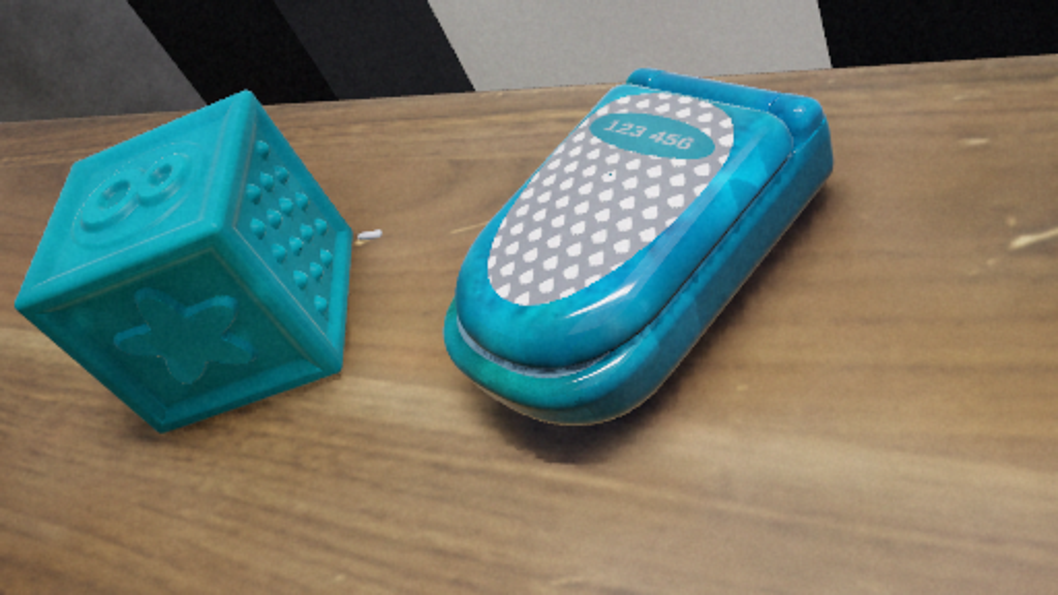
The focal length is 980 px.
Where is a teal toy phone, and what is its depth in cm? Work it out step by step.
Location: (567, 259)
Opposite edges: (497, 400), (749, 87)
Size in the image = √((749 - 497)² + (400 - 87)²) = 402 px
True size ≈ 8.6 cm
Depth = focal length × true size / size in the image = 980 × 8.6 / 402 = 21.0 cm
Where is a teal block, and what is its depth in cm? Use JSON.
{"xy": [246, 263], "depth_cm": 21.6}
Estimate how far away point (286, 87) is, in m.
0.737
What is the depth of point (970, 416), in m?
0.172
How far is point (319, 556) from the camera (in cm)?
20.8
